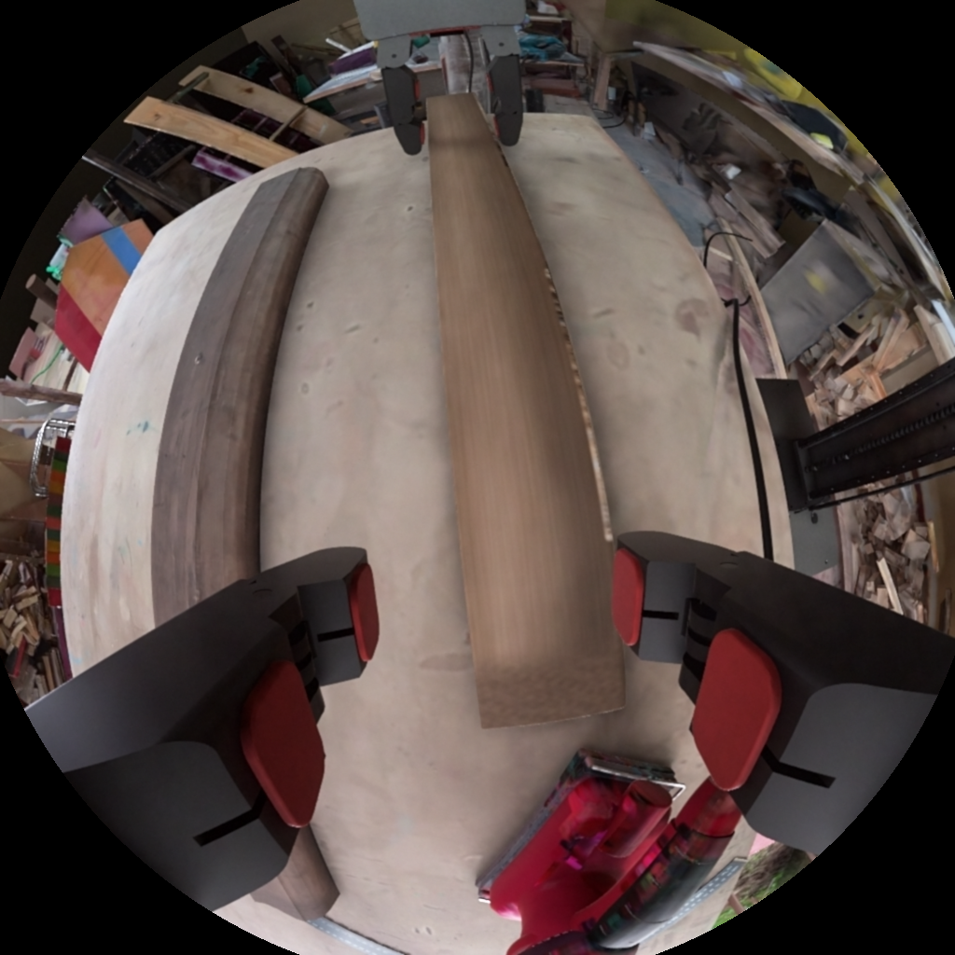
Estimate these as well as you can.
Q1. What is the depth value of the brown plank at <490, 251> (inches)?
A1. 10.3 inches

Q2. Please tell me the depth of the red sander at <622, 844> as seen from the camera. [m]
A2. 0.119 meters

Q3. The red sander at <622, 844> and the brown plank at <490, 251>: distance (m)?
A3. 0.458 meters

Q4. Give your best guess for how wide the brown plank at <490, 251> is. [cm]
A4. 9.5 centimeters

